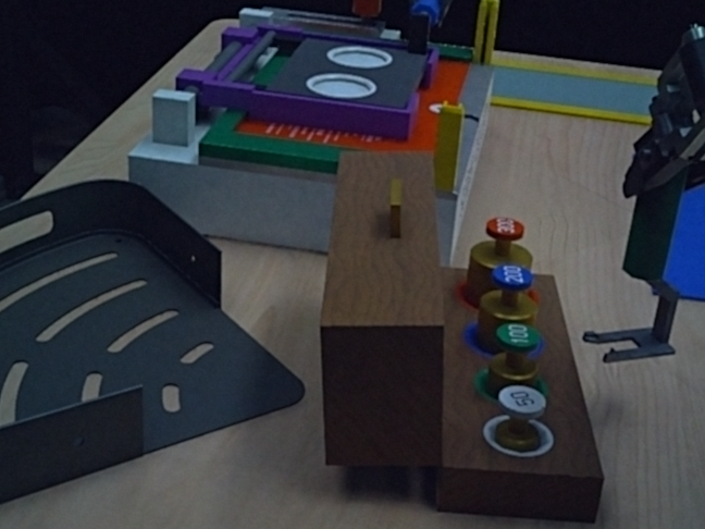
Between the tester at (334,71) and the weight at (515,438), which is at greater depth?
[A] the tester
[B] the weight
A
Depth estimate for the point at (625,49), please.
[A] 3030 millimetres
[B] 1330 millimetres
[C] 2007 millimetres
C
How far is it from the slotted corner shelf tray at (93,429) over to the tester at (334,71)?
[A] 1175 millimetres
[B] 383 millimetres
[C] 671 millimetres
B
What distance separates the point at (613,12) from the weight at (515,438)?
[A] 1567 millimetres
[B] 4578 millimetres
[C] 2678 millimetres
A
Which of the slotted corner shelf tray at (93,429) and the point at (12,180) is the camera farther from?
[A] the slotted corner shelf tray at (93,429)
[B] the point at (12,180)
B
Tell me if the point at (306,133) is farther away than the point at (338,381).
[A] Yes
[B] No
A
